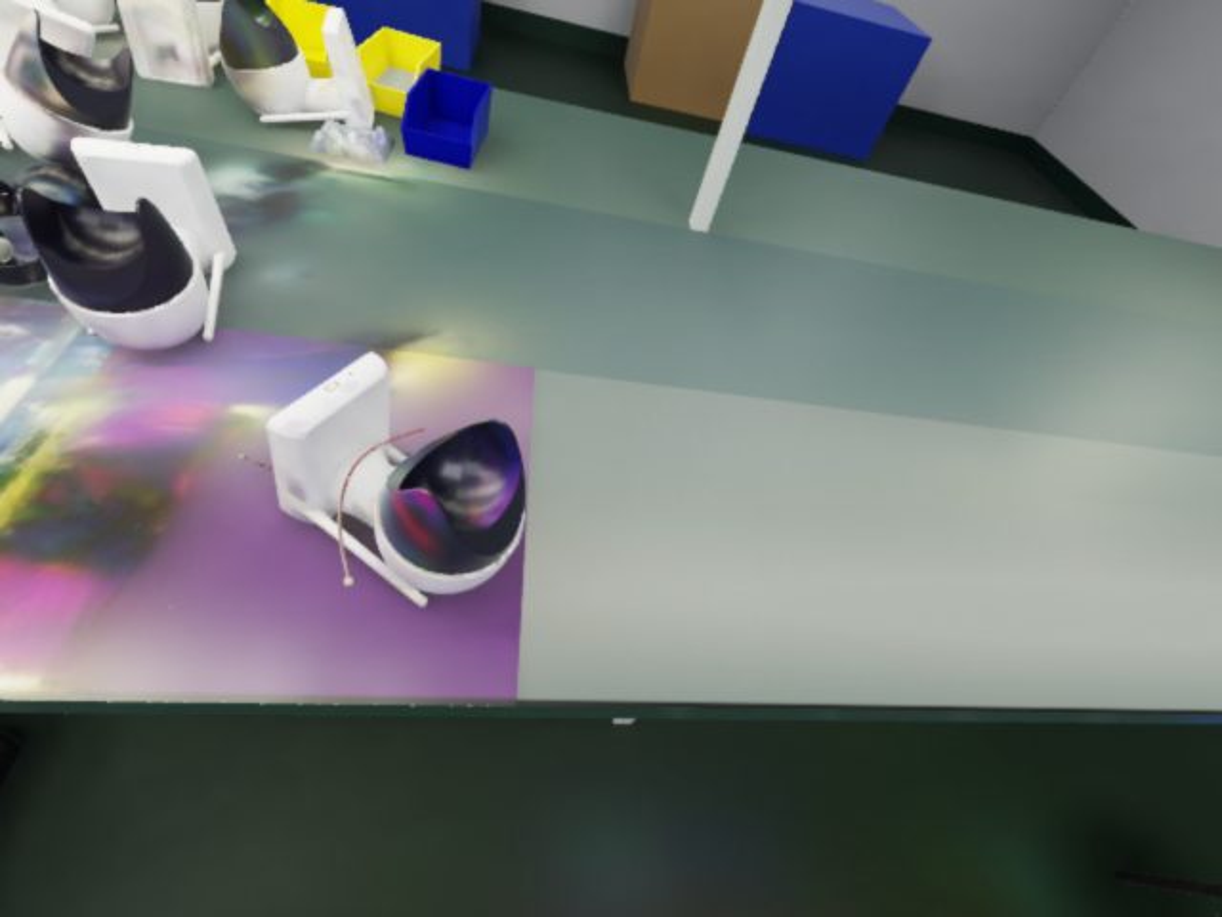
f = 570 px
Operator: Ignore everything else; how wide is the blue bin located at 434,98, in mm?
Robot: 148 mm
